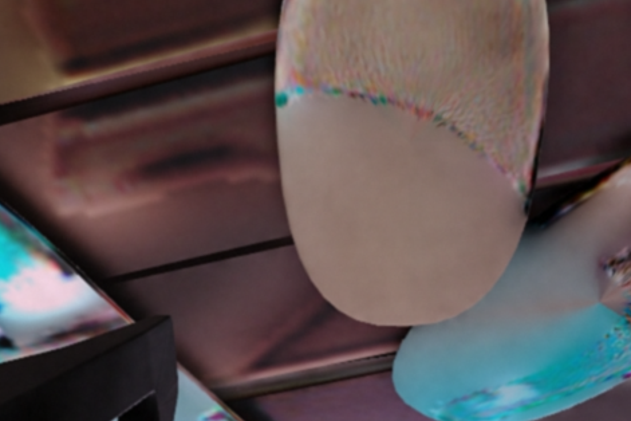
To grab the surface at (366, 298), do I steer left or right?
left
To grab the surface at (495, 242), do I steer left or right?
right
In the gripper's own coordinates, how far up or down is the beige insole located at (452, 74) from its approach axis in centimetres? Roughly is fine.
up: 2
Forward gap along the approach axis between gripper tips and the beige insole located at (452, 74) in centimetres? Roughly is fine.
7
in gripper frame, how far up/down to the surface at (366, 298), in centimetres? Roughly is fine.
down: 4
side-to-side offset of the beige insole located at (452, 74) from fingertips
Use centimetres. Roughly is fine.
right: 1
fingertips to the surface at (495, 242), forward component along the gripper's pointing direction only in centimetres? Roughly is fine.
9
